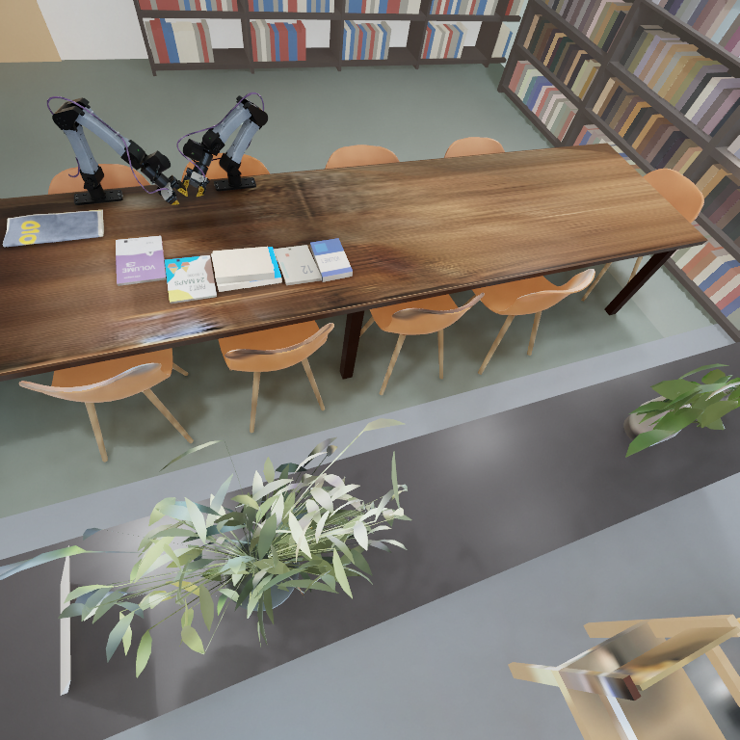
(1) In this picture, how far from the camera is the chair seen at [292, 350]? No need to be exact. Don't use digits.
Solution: One hundred sixty-five centimetres
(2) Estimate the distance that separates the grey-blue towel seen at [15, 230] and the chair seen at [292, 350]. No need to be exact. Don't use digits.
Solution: One hundred thirty-one centimetres
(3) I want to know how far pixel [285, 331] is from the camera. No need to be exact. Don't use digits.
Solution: Two hundred nine centimetres
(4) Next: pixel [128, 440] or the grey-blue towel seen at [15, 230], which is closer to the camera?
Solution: The grey-blue towel seen at [15, 230]
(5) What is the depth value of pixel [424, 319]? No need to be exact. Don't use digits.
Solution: One hundred ninety-two centimetres
